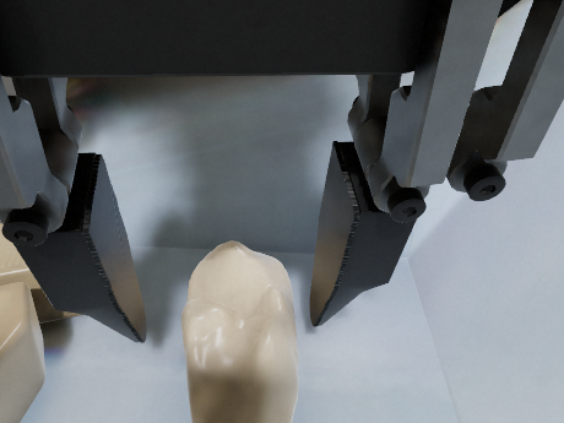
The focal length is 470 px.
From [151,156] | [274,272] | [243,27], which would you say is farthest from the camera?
[151,156]

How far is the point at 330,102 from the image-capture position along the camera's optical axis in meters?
0.26

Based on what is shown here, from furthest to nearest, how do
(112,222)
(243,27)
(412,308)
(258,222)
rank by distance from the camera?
(258,222), (412,308), (112,222), (243,27)

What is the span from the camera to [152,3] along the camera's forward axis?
0.168 ft

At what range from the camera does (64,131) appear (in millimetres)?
84

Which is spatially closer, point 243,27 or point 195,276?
point 243,27

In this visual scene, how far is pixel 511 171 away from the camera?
163 mm

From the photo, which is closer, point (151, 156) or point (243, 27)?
point (243, 27)

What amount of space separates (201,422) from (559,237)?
0.334 ft

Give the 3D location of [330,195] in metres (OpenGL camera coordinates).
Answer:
(0.011, 0.004, -0.105)

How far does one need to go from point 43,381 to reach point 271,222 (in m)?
0.12

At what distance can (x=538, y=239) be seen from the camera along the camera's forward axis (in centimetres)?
13.1

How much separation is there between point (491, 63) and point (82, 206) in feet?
0.71

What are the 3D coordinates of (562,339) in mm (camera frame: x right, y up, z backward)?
(64, -29, -106)

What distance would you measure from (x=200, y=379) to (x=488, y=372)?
0.07 m

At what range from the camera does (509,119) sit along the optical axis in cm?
6.4

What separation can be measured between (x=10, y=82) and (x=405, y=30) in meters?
0.29

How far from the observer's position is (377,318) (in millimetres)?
164

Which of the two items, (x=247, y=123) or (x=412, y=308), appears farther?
(x=247, y=123)

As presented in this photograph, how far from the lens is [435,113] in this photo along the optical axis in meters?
0.06

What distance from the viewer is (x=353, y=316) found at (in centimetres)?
16.5

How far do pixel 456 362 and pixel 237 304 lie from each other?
0.218ft

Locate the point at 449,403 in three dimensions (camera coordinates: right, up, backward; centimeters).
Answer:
(4.6, -5.3, -12.8)
